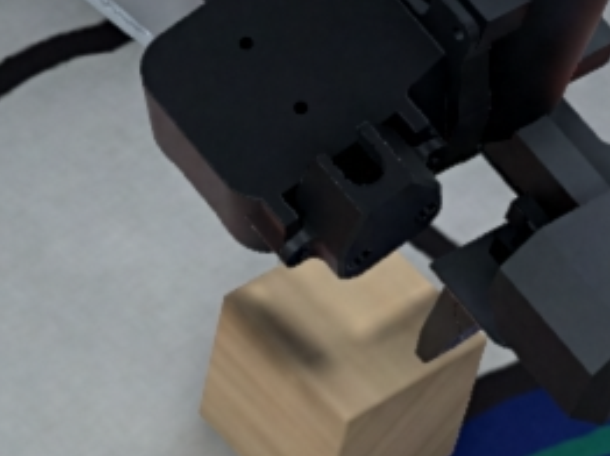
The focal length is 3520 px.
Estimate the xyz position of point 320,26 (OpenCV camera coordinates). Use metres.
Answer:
(0.003, -0.044, 0.780)

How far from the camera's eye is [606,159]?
0.83 m

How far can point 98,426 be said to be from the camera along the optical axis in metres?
0.94

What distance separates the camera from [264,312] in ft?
2.98

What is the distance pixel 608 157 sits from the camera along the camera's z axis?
0.83 metres

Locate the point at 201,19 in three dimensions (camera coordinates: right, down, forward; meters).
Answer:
(-0.023, -0.046, 0.782)

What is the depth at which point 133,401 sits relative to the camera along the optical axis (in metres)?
0.95

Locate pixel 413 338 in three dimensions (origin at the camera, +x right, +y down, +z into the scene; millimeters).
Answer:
(28, 29, 912)

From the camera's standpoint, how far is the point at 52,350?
0.95 meters

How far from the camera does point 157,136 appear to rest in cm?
79.7

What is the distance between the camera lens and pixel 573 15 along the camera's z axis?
0.78 meters

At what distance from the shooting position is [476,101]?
78.4 cm
